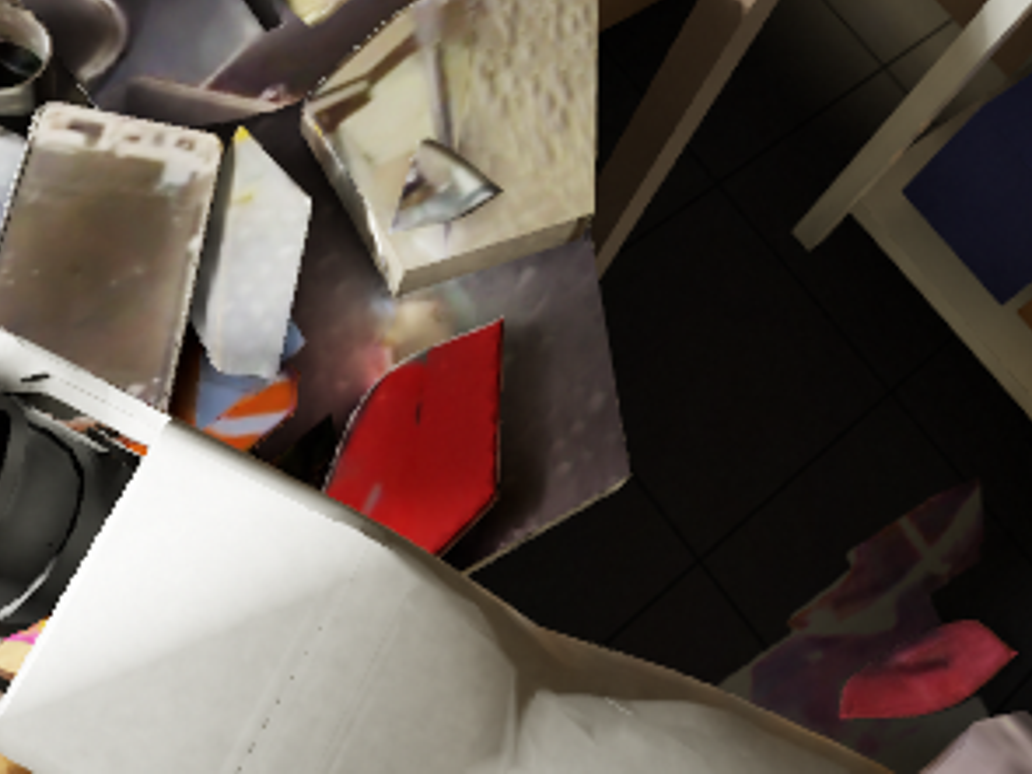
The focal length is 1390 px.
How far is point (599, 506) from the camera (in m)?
1.388
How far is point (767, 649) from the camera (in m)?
1.367
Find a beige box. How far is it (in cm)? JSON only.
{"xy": [453, 68], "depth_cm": 72.3}
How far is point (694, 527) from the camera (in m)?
1.405
